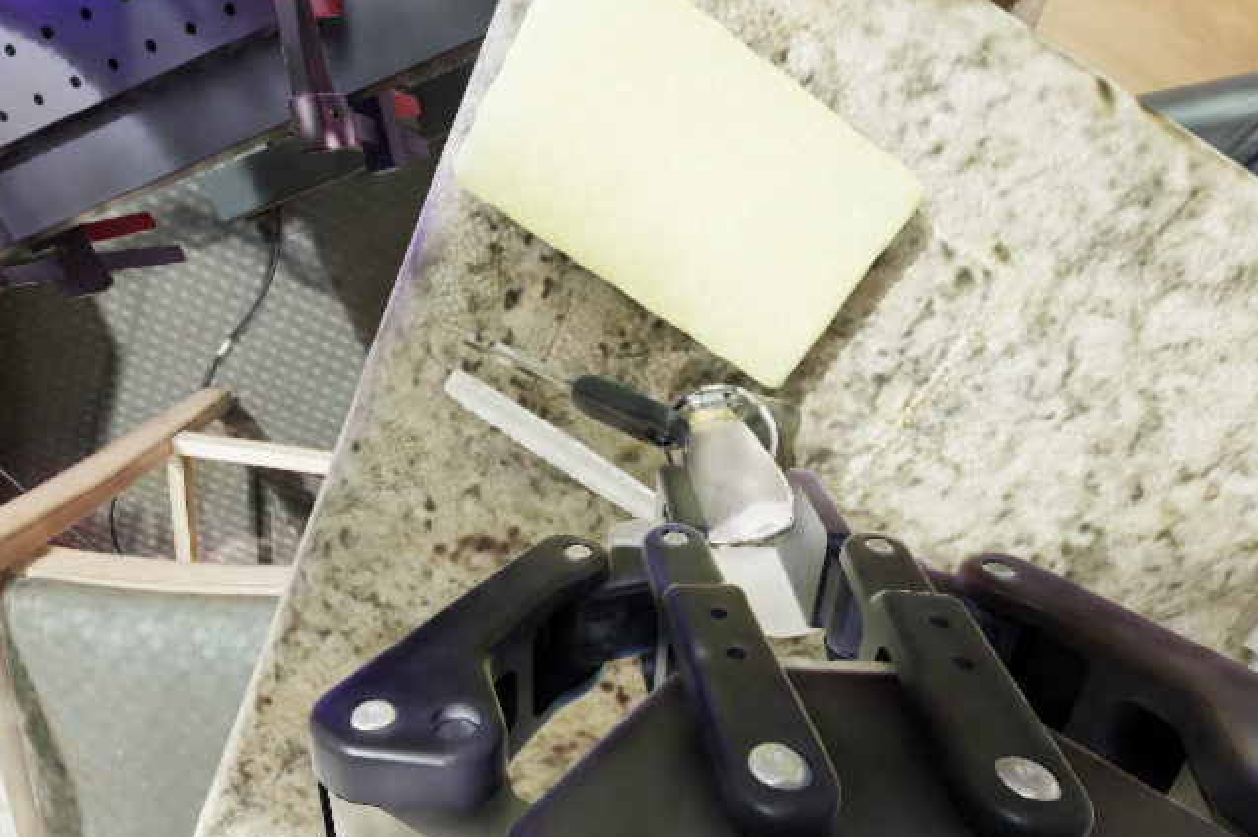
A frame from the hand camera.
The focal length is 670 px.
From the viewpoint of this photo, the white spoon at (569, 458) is 23.5 centimeters away.
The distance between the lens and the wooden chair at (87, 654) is 68.5 centimeters.
